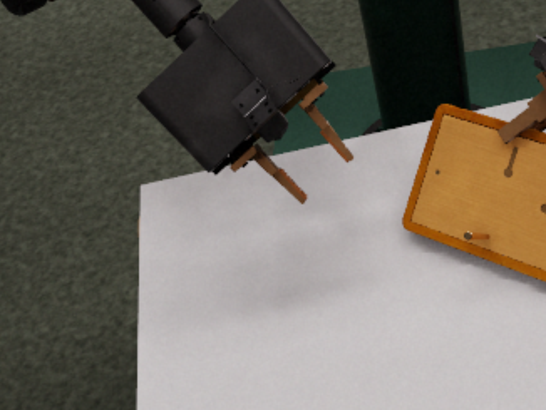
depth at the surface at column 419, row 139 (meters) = 1.1
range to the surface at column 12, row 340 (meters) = 1.8
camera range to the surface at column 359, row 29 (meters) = 2.2
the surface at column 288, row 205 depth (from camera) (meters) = 1.0
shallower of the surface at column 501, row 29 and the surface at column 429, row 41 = surface at column 429, row 41
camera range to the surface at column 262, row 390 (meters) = 0.9
